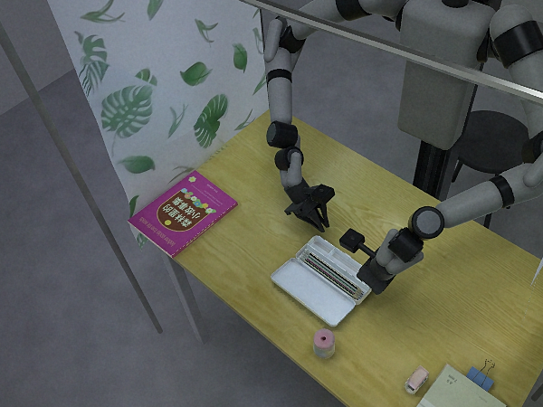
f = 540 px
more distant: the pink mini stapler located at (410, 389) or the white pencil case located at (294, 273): the white pencil case
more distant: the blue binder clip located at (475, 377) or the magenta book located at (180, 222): the magenta book
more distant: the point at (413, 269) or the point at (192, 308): the point at (192, 308)
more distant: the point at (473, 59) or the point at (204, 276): the point at (204, 276)
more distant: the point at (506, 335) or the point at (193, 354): the point at (193, 354)
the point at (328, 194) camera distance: 1.24 meters
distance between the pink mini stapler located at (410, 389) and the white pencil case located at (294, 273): 0.38 meters
